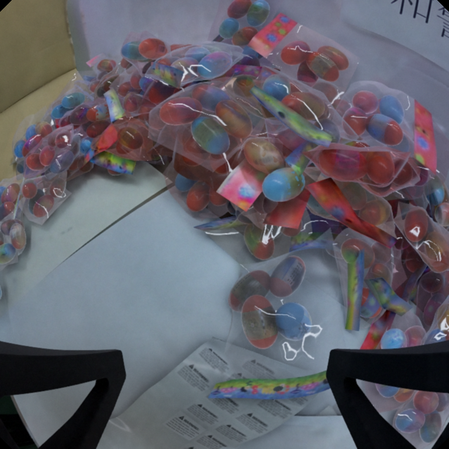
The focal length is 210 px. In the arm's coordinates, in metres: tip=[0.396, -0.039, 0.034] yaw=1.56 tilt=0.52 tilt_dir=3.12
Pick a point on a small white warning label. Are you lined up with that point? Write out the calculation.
Small white warning label: pixel (181, 425)
Where the gripper would land: (225, 365)
Error right in the image ≈ -0.036 m
Error up in the image ≈ -0.059 m
Image right, in the arm's axes = (cos(yaw), sin(yaw)) = (cos(1.56), sin(1.56)) = (0.011, 1.000)
Image up, in the arm's axes = (-sin(yaw), cos(yaw)) = (-1.000, 0.011)
Move = error right × image right + error up × image up = -0.036 × (0.011, 1.000) + (-0.059) × (-1.000, 0.011) = (0.059, -0.037) m
New position = tip + move = (0.396, -0.039) + (0.059, -0.037) = (0.455, -0.076) m
Length of the move = √(0.059² + (-0.037)²) = 0.070 m
Lined up (within 0.02 m)? 0.070 ≥ 0.02, so no
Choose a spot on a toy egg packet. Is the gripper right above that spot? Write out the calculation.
Toy egg packet: pixel (194, 65)
Where the gripper would land: (225, 365)
Error right in the image ≈ -0.031 m
Error up in the image ≈ 0.238 m
Image right, in the arm's axes = (cos(yaw), sin(yaw)) = (cos(1.56), sin(1.56)) = (0.011, 1.000)
Image up, in the arm's axes = (-sin(yaw), cos(yaw)) = (-1.000, 0.011)
Move = error right × image right + error up × image up = -0.031 × (0.011, 1.000) + 0.238 × (-1.000, 0.011) = (-0.238, -0.028) m
New position = tip + move = (0.396, -0.039) + (-0.238, -0.028) = (0.158, -0.067) m
Length of the move = √((-0.238)² + (-0.028)²) = 0.240 m
Lined up (within 0.02 m)? 0.240 ≥ 0.02, so no
